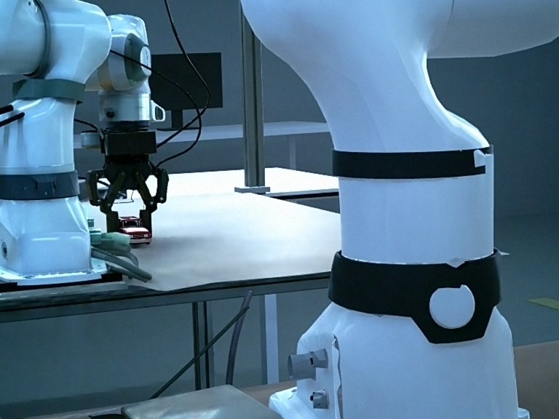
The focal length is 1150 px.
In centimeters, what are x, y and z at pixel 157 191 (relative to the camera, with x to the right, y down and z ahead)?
(-21.1, -3.1, 199.9)

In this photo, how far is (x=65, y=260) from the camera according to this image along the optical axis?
5.110 ft

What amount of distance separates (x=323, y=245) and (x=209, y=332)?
3.155 feet

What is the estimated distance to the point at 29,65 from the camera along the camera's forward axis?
5.292 feet

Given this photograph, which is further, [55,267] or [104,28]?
[104,28]

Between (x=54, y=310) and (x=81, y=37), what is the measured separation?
1.277 ft

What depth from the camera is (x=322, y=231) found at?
2.057m

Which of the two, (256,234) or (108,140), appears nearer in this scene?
(108,140)

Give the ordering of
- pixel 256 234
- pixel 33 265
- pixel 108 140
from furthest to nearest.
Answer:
1. pixel 256 234
2. pixel 108 140
3. pixel 33 265

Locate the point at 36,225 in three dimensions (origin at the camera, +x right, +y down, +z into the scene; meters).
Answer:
(-0.329, 0.021, 1.565)

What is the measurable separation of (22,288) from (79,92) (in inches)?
11.77

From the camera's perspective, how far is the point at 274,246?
74.38 inches

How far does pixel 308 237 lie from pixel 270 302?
5.517 feet

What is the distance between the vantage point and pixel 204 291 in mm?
1721

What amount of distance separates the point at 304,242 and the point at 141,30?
0.449 meters

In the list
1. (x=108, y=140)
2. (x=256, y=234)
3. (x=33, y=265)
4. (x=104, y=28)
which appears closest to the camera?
(x=33, y=265)

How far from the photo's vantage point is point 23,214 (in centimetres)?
158.1

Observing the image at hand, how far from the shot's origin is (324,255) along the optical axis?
5.845 feet

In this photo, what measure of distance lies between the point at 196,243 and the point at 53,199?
399 mm

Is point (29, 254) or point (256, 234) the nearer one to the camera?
point (29, 254)

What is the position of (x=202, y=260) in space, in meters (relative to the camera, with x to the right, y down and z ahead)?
(-0.118, 0.078, 1.775)

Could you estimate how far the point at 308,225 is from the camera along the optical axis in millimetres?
2154

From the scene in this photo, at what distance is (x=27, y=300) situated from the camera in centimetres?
156.1
